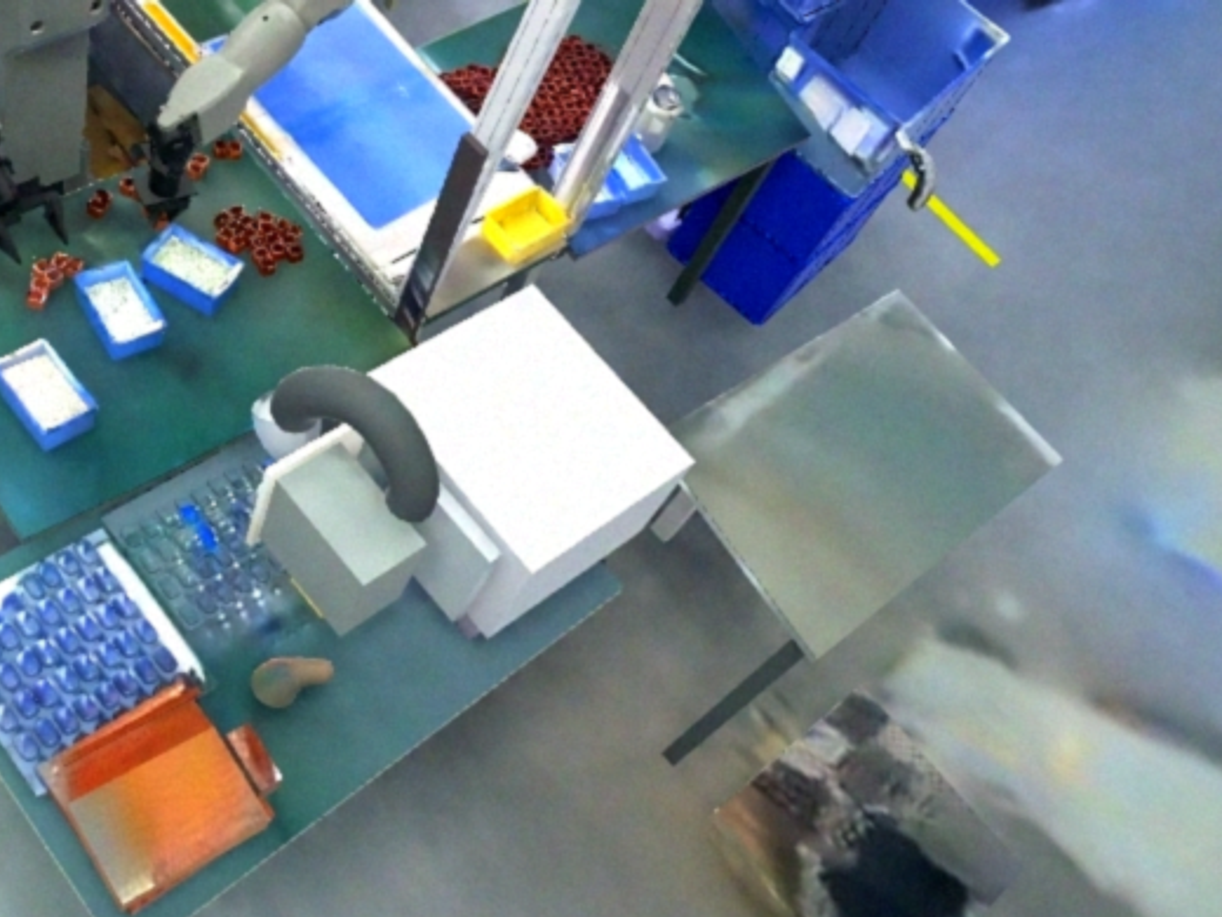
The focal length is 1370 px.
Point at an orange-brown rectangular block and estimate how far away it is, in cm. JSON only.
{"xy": [137, 767], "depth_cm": 206.8}
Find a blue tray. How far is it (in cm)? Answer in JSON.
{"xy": [22, 412], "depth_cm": 230.6}
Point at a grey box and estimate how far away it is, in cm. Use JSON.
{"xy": [348, 579], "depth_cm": 209.6}
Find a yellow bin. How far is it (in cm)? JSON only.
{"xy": [527, 231], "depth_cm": 284.2}
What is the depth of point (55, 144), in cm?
276.3
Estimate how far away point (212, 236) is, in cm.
263.1
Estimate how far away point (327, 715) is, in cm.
226.0
